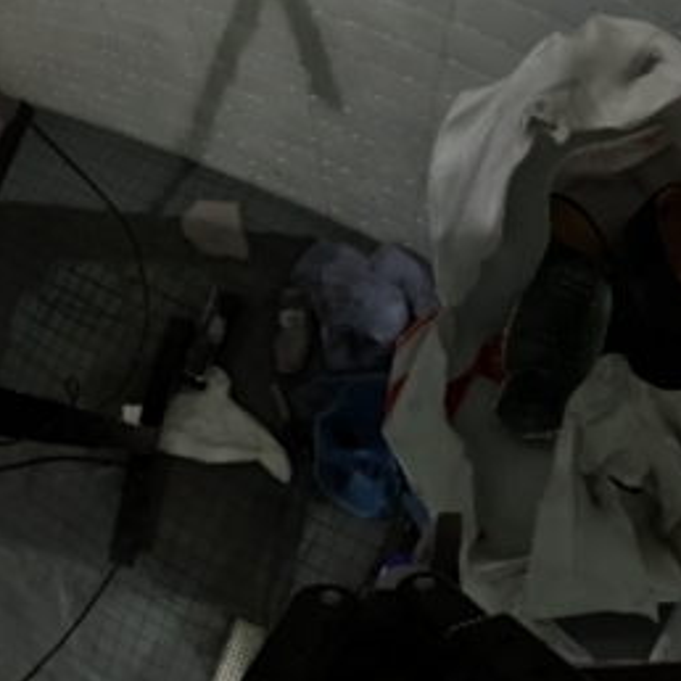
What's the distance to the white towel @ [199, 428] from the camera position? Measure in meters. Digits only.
1.35
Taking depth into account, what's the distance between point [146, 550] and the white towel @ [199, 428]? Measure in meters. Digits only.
0.32
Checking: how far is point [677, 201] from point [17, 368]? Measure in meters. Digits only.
1.56
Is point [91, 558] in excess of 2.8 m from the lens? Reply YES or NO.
NO
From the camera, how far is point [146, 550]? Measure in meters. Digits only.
1.31
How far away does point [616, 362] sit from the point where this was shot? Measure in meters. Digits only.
0.23
